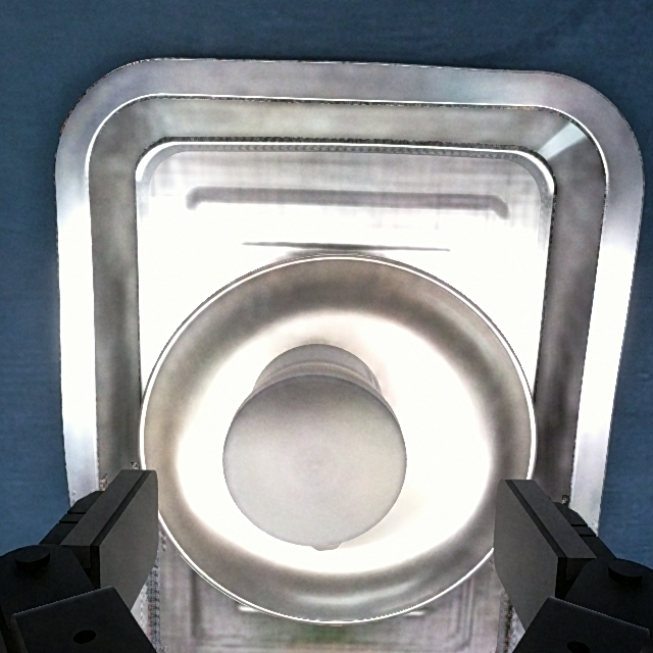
[request] Which is at a greater distance from the camera, pixel <640, 646> or pixel <479, 450>? Tell me briefly.
[reply] Probably pixel <479, 450>.
[request] Tell me the distance from the viewpoint to pixel <397, 348>. Tell me briefly.
[reply] Around 23.3 centimetres.
[request] Depth reading at pixel <155, 385>? Tell me briefly.
[reply] Estimated at 22.3 centimetres.
[request] Compute the depth of pixel <186, 389> in camera coordinates. Tell me briefly.
[reply] 23.3 centimetres, roughly.
[request] Which lies at the greater depth: pixel <96, 274> or pixel <231, 646>? Answer in a sentence.
[reply] The farther one is pixel <231, 646>.
